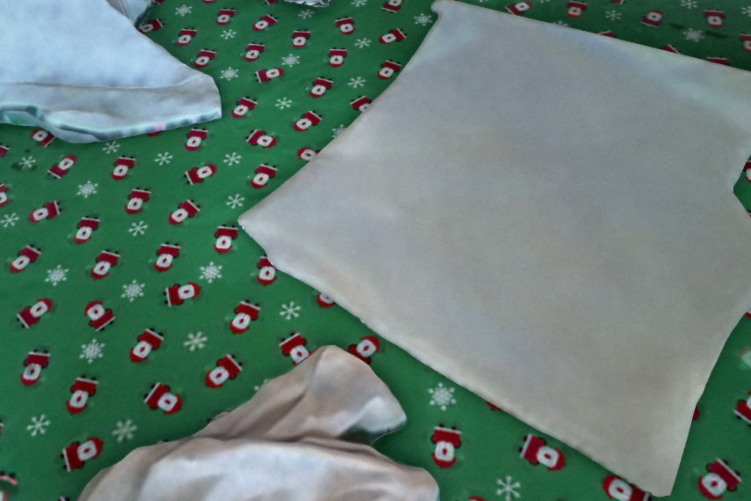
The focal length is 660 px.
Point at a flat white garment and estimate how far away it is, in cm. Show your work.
Pixel: (553, 229)
Endpoints: (379, 95), (748, 309)
Apparent span = √((748 − 379)² + (309 − 95)²) = 427 px
True span ≈ 26.3 cm
Depth = focal length × true span ÷ apparent span = 660 × 26.3 ÷ 427 = 40.7 cm
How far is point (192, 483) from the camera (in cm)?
31.4
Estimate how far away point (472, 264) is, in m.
0.391
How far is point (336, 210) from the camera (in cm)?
42.1
